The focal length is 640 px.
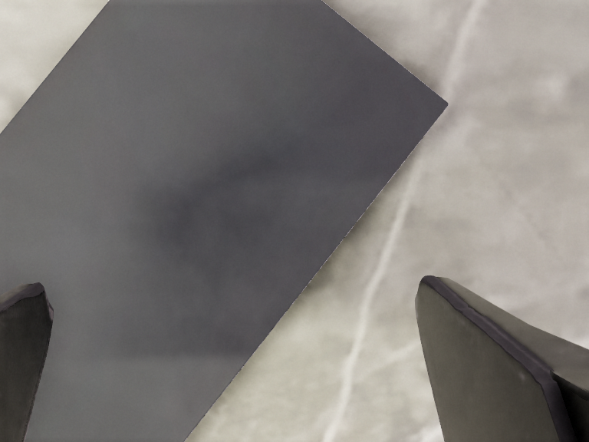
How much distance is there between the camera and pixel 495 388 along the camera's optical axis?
0.344 feet

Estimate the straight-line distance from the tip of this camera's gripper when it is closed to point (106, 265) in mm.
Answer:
63

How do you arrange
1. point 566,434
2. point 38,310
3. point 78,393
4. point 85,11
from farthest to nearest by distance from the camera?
point 85,11 > point 78,393 > point 38,310 > point 566,434

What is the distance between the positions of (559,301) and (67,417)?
0.540ft

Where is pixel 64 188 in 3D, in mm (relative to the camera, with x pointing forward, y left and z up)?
(189, 68, 10)

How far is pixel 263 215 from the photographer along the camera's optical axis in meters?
0.192

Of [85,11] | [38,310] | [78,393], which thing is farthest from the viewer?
[85,11]

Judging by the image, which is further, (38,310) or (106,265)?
(106,265)

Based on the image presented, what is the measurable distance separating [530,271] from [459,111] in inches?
2.37

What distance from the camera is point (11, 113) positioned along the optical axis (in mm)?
213

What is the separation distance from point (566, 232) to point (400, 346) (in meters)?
0.070

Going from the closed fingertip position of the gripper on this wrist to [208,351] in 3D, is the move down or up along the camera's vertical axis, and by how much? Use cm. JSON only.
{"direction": "down", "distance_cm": 2.7}

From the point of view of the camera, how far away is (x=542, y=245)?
22.3cm

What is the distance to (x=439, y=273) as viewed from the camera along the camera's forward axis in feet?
0.724

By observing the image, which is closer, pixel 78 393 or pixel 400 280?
pixel 78 393

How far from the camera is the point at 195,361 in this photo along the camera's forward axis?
0.191 m

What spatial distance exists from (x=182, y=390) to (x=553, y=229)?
0.444ft

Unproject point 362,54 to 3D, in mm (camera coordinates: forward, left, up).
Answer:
(194, -20, 50)

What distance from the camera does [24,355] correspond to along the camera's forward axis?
0.134m

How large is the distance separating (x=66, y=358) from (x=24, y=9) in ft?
0.380

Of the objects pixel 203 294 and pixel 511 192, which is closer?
pixel 203 294

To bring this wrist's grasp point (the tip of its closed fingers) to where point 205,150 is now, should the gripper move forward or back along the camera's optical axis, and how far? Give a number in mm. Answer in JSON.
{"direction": "forward", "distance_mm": 48}

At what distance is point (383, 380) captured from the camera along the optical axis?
21.9cm

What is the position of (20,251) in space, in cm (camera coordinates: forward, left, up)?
(18.8, 8.0, -0.9)

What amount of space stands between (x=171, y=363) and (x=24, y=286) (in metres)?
0.061

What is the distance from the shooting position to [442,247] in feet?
0.724

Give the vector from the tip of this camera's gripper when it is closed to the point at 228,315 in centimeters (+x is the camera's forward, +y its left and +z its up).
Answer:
(4.8, 0.7, -1.7)
